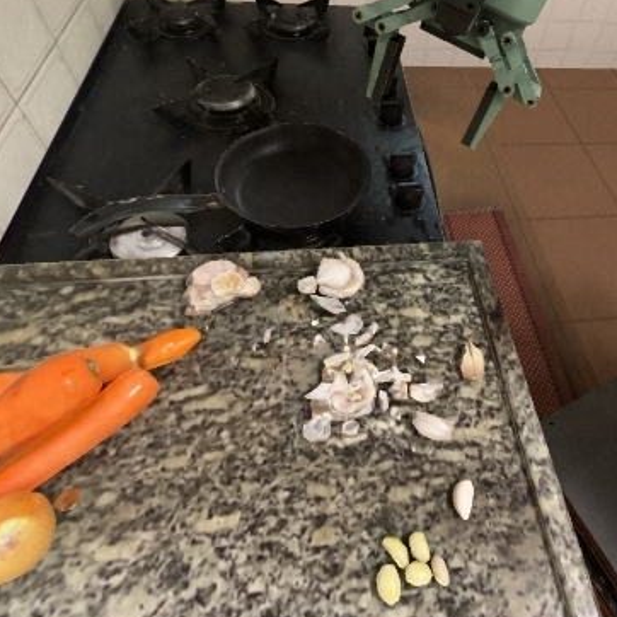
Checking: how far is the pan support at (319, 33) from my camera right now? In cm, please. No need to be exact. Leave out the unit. 80
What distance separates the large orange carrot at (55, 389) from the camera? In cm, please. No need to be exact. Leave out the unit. 35
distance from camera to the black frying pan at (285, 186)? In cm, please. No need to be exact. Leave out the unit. 56
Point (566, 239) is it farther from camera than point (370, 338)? Yep
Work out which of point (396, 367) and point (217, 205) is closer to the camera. point (396, 367)
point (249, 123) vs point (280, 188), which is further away point (249, 123)
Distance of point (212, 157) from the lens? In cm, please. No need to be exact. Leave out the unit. 66
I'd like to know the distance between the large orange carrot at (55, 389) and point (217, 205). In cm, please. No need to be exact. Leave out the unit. 25
